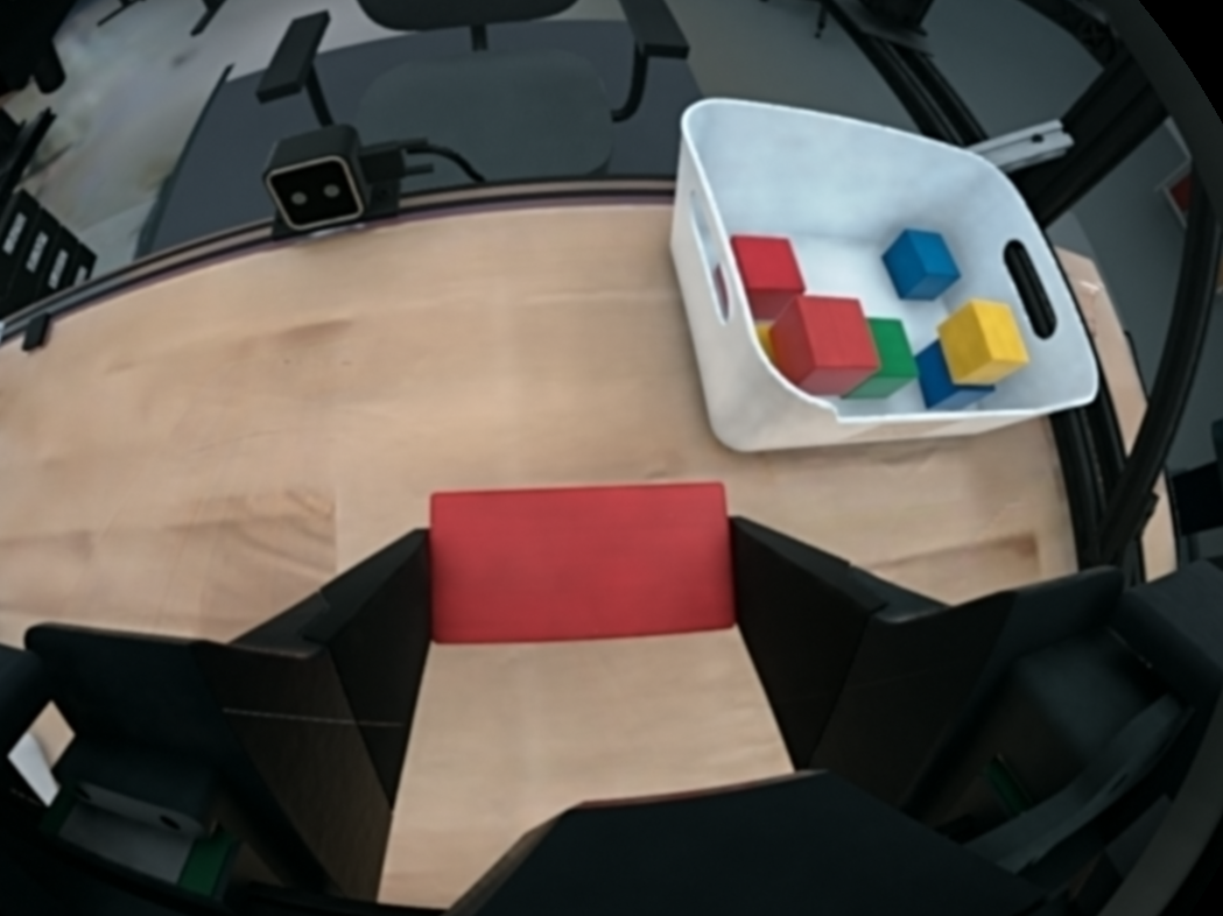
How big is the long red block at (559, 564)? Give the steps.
Real size ≈ 5.9 cm
Opposite edges: (431, 569), (730, 558)
Size in pixels = √((730 - 431)² + (569 - 558)²) = 299 px
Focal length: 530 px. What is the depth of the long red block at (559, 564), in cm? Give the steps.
Distance = focal length × real size / size in pixels = 530 × 5.9 / 299 = 10.5 cm
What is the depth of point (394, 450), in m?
0.220
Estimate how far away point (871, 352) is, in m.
0.165
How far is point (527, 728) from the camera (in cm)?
19.7
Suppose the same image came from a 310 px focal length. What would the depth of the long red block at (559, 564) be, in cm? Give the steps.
Distance = focal length × real size / size in pixels = 310 × 5.9 / 299 = 6.1 cm
